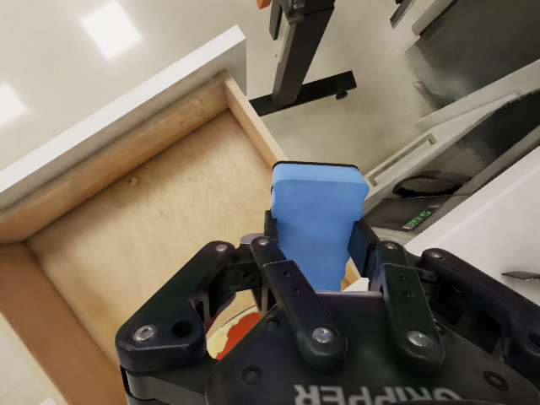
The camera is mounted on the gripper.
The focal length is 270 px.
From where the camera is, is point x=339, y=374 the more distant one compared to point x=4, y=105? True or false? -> False.
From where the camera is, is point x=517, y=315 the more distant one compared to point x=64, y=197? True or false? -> False.
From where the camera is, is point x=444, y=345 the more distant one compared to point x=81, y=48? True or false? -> False.
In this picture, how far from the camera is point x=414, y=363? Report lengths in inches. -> Roughly 2.6 in.
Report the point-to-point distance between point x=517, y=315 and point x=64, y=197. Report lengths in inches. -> Roughly 17.4 in.
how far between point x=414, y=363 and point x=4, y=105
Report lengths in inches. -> Roughly 59.8 in.
